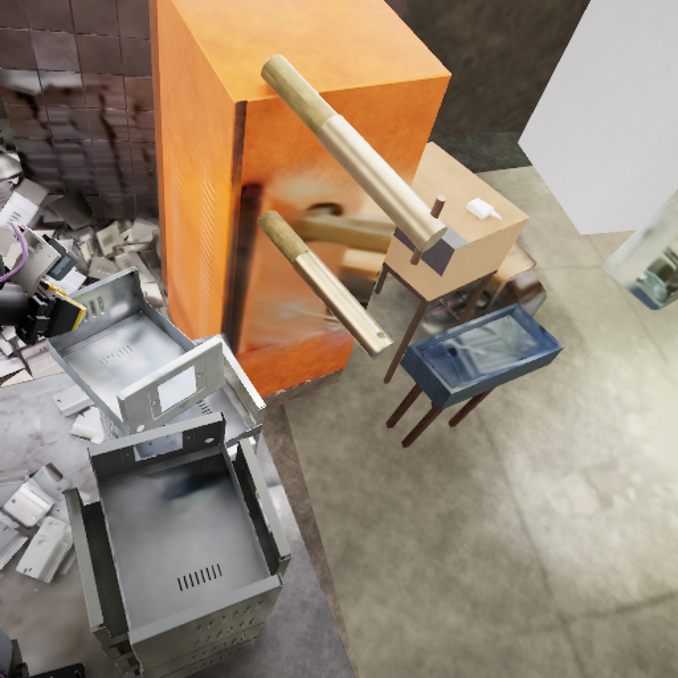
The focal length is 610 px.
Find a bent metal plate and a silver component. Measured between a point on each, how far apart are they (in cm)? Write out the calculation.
Bent metal plate: at (49, 552), depth ≈ 95.5 cm
Silver component: at (28, 503), depth ≈ 98.8 cm
Offset across the image ≈ 8.5 cm
Depth offset = 98.8 - 95.5 = 3.3 cm
Total distance = √(offset across the image² + depth offset²) = √(8.5² + 3.3²) = 9.1 cm
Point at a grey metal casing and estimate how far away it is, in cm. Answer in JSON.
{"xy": [179, 364], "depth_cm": 77.9}
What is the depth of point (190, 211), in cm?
151.8
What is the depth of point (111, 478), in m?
0.74
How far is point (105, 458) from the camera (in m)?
0.70
